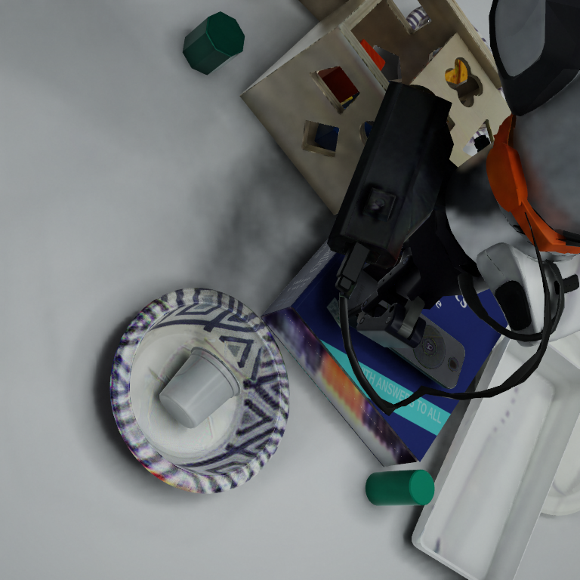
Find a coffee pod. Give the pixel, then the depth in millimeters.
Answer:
(201, 380), 665 millimeters

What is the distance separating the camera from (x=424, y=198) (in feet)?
1.846

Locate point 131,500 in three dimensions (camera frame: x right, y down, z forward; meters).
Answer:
(-0.116, 0.154, 0.659)

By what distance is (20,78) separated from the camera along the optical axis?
677 millimetres

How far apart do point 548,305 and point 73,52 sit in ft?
1.382

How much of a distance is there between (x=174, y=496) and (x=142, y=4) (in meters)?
0.405

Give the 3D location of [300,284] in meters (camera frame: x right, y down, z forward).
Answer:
(0.009, -0.005, 0.760)

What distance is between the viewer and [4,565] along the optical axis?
59.7cm

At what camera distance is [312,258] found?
79.9cm

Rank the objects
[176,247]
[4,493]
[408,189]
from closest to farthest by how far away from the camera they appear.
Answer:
[408,189], [4,493], [176,247]

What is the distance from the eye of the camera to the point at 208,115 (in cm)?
77.2

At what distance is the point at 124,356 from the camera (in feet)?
2.097

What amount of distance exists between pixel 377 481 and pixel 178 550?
192 millimetres

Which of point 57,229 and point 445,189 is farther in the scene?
point 57,229

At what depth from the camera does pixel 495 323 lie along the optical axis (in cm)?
55.5

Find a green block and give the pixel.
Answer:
[205,59]

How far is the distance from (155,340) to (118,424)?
0.287 feet

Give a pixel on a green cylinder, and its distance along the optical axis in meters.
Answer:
[415,481], 0.745 meters

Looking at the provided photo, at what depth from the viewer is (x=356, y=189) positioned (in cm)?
55.5

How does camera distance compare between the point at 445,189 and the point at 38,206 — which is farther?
the point at 38,206
